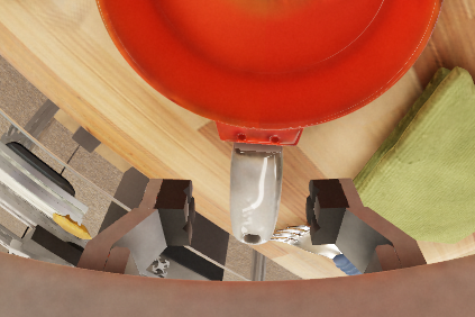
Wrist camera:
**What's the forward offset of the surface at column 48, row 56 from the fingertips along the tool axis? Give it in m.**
It's 0.031m.

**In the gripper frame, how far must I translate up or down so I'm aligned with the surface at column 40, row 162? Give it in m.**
It's 0.044m down in the gripper's frame.

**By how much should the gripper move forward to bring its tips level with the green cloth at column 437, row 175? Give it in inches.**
Still 0.3in.

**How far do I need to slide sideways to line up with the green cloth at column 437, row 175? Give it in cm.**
8.4cm right or so.

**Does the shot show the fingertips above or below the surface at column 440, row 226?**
The fingertips appear above the surface at column 440, row 226 in the shot.

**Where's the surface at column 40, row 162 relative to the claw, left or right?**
Looks like left.

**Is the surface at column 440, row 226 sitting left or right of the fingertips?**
That's right.

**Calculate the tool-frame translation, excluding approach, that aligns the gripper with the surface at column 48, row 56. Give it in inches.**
Move the gripper 3.5in left and 1.8in up.

